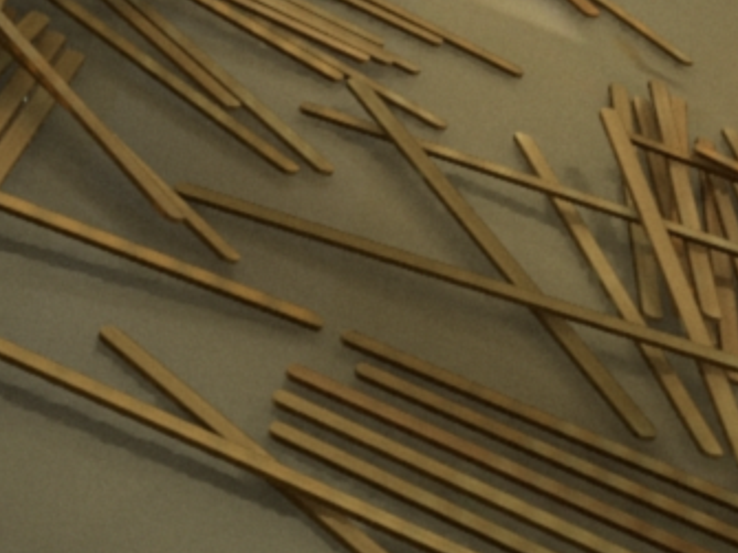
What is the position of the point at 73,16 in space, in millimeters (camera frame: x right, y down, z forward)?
(-65, -57, 543)

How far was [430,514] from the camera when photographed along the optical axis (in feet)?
1.37

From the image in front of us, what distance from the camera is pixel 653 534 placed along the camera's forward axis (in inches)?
17.15

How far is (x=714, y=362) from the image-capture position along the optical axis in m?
0.49

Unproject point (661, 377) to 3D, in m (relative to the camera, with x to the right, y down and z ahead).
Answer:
(0.059, 0.020, 0.492)

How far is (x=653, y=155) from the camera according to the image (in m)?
0.60

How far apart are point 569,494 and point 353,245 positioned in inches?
3.14

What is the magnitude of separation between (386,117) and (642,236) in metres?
0.06

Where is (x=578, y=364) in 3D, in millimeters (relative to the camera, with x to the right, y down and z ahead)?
(41, 17, 484)

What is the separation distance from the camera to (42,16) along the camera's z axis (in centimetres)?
53.0

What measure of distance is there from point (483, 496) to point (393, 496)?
0.02 metres

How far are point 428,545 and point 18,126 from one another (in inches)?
5.45

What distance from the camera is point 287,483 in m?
0.40

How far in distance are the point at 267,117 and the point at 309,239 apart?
0.05 m

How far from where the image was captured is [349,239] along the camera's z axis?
493 millimetres

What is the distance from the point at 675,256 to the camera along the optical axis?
529 mm

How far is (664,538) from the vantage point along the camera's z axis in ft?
1.43
